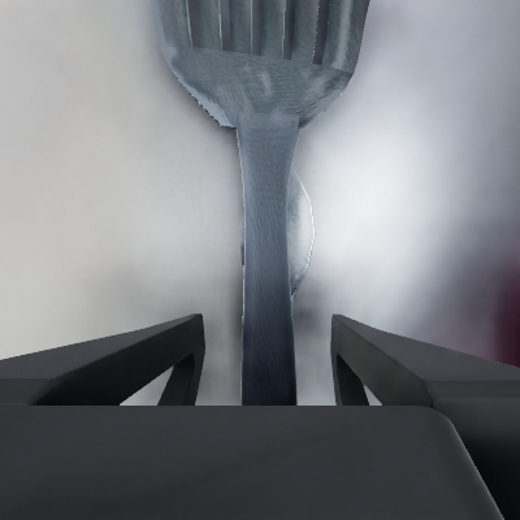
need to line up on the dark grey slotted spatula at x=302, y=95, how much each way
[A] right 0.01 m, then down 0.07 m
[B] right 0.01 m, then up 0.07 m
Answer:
B
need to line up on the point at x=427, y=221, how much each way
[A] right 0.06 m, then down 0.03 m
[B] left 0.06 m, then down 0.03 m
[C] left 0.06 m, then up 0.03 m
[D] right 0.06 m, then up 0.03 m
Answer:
D
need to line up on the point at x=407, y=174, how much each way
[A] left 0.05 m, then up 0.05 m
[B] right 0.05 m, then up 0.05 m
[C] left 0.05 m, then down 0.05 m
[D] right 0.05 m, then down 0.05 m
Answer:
B
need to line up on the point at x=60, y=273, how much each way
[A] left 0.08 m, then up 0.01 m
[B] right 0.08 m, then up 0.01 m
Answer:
A
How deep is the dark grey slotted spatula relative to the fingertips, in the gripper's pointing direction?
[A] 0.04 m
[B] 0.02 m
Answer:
A
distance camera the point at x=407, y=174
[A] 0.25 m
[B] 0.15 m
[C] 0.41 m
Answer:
B
